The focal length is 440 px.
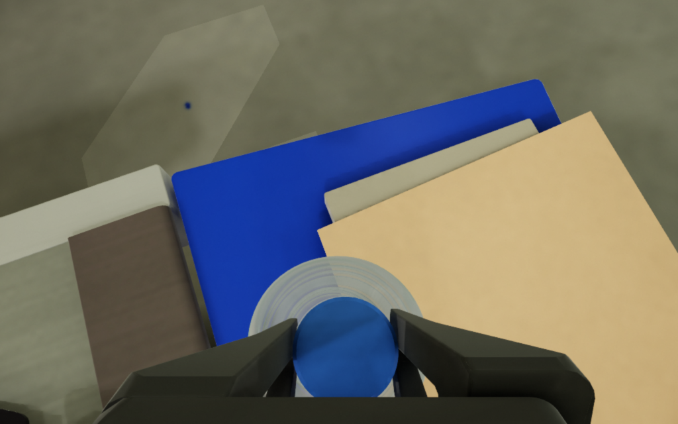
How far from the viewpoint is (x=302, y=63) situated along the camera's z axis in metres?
1.611

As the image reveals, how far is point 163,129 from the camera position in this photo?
1.529 metres

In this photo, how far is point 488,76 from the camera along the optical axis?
62.66 inches

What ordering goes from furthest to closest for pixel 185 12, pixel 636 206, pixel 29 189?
1. pixel 185 12
2. pixel 29 189
3. pixel 636 206

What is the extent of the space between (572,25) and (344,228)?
5.365ft

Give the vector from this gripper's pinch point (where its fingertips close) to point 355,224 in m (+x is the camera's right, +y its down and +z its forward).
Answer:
(0.016, -0.026, 0.342)

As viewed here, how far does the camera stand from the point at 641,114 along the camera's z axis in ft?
5.061

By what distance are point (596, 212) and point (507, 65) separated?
1281 mm

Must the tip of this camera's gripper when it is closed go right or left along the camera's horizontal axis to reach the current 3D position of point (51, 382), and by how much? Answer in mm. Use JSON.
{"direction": "left", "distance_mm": 307}

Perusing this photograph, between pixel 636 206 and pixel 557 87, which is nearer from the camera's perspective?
pixel 636 206

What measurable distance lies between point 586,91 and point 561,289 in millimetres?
1382

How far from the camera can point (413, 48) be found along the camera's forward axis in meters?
1.629

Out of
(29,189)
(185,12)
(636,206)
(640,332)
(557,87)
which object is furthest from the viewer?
(185,12)

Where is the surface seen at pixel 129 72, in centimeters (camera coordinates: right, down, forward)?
(-76.7, -51.0, 160.1)

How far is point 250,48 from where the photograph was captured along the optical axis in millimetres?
1632

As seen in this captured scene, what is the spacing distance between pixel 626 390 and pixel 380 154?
361mm

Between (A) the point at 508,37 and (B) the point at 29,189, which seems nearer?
(B) the point at 29,189

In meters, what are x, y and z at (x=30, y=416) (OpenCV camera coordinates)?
(-0.321, 0.212, 0.455)

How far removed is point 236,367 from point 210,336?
4.392 feet

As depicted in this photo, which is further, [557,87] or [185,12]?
[185,12]

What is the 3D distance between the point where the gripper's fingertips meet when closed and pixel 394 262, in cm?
33.4

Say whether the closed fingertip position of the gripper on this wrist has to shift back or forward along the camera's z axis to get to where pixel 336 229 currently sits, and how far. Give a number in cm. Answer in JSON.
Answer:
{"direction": "forward", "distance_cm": 34.0}

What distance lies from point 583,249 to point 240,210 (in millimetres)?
392

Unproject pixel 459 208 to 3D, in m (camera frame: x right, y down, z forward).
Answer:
(0.136, -0.004, 0.494)

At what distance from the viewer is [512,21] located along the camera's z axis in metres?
1.665

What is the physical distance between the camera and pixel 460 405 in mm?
65

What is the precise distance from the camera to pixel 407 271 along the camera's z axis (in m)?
0.472
